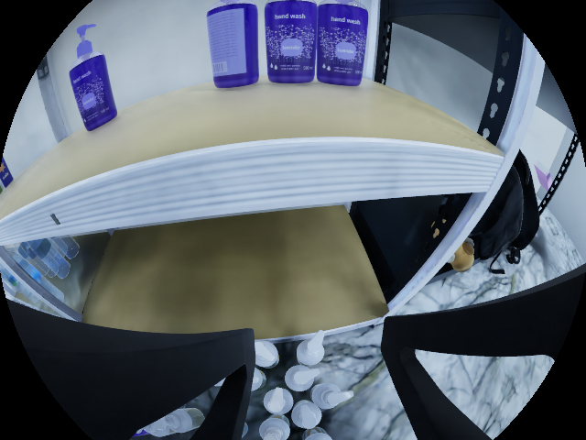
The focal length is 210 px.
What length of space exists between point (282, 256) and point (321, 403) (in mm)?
374

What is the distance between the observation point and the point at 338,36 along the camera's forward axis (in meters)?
0.19

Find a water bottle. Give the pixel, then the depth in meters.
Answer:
(64, 263), 0.417 meters

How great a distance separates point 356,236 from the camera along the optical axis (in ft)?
1.94

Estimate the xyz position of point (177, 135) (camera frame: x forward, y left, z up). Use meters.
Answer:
(0.116, 0.079, 0.058)

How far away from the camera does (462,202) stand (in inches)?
9.03

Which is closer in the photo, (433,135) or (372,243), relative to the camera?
(433,135)

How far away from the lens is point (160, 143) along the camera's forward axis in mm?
109

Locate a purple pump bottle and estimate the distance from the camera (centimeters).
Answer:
(233, 39), 18.3 centimeters

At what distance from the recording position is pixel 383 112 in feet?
0.50

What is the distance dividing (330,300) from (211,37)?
0.55 metres

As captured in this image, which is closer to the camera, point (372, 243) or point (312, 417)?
point (312, 417)

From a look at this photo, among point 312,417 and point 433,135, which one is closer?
point 433,135

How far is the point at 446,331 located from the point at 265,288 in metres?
0.48

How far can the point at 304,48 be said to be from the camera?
0.665 ft

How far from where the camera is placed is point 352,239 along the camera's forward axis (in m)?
0.58

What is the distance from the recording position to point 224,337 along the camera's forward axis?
0.04 m

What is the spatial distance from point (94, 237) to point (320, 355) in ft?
3.06

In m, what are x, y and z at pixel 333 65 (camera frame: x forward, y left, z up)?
(0.222, -0.056, 0.211)
